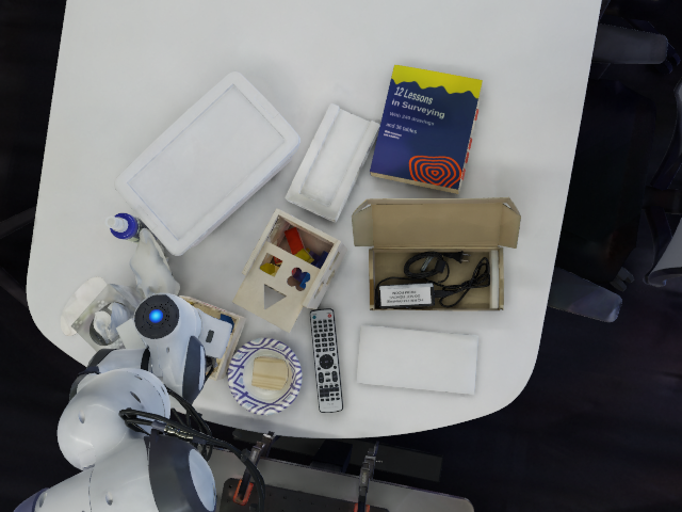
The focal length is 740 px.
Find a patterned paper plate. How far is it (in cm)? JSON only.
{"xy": [268, 400], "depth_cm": 149.7}
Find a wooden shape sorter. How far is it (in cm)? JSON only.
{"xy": [289, 316], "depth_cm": 138.4}
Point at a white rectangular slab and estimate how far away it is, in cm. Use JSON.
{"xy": [422, 351], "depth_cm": 147.3}
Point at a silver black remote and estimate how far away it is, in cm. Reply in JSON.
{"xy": [326, 321], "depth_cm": 148.4}
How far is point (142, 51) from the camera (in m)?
1.604
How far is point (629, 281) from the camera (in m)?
2.138
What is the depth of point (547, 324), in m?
2.191
